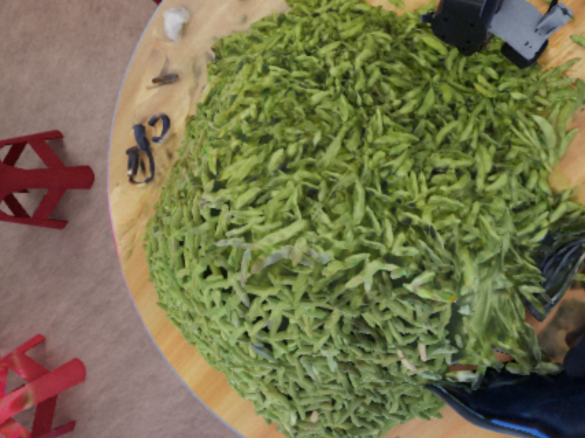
Point (162, 245) sits 69.8 cm from the camera.
From the viewpoint of this photo, point (502, 211) is 51.2 cm away.
The camera sees point (352, 362) at a depth of 60.2 cm.
Point (419, 54) lies at a distance from point (408, 383) of about 52.9 cm.
From where the picture was taken, point (491, 294) is about 55.9 cm away.
